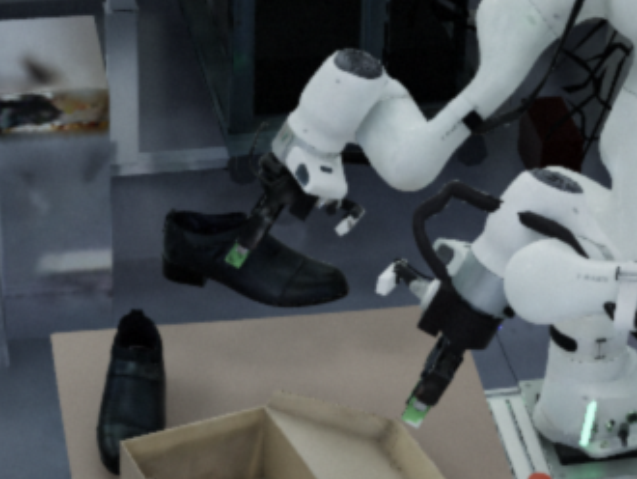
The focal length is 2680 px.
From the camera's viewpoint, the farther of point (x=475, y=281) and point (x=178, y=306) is point (x=178, y=306).
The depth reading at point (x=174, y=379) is 3.83 meters.
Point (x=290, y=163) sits 3.67 meters from the camera.
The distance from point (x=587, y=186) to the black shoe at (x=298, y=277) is 0.42 meters.
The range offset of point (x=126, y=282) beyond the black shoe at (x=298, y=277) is 1.84 meters.
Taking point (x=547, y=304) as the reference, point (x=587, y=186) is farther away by 0.72 meters.
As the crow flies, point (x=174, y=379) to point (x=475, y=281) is 0.80 meters.
